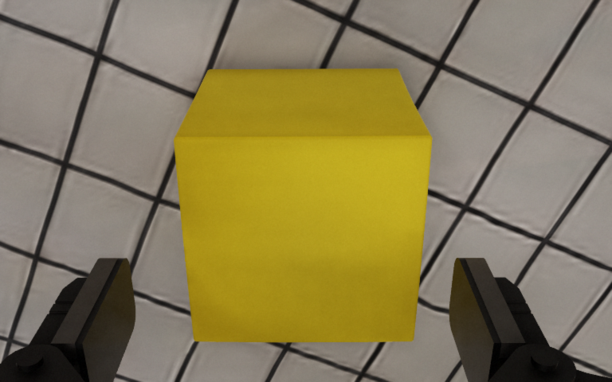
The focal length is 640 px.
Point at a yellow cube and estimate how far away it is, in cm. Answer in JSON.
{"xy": [257, 146], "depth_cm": 17.4}
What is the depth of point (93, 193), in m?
0.259
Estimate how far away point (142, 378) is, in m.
0.298
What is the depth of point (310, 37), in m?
0.230
